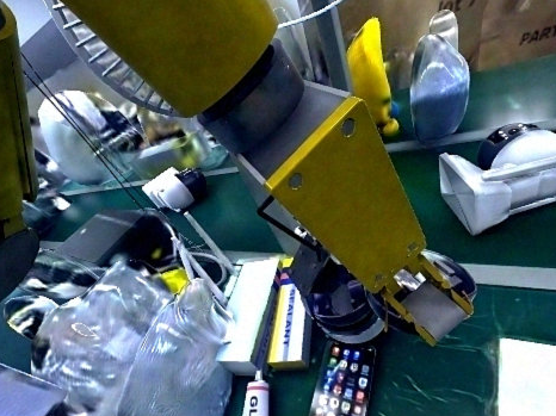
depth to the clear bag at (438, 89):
73 centimeters
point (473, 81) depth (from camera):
97 centimeters
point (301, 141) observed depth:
10 centimeters
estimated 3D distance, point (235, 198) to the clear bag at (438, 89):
66 centimeters
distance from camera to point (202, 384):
40 centimeters
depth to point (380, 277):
14 centimeters
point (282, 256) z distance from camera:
64 centimeters
